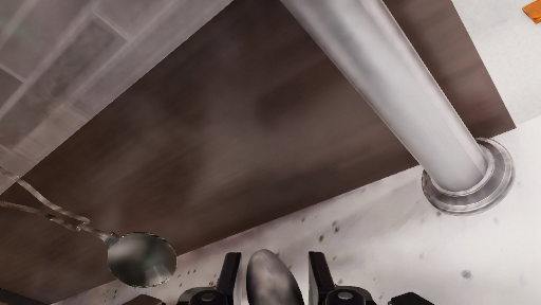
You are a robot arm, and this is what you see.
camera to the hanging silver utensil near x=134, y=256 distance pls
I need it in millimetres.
about 222 millimetres
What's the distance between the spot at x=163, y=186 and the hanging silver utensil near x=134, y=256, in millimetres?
about 55 millimetres
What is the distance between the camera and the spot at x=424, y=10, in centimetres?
about 15.6 centimetres
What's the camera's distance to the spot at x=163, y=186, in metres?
about 0.264 metres
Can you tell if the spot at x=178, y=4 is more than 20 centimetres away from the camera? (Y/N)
N
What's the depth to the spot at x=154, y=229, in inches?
about 12.2 inches
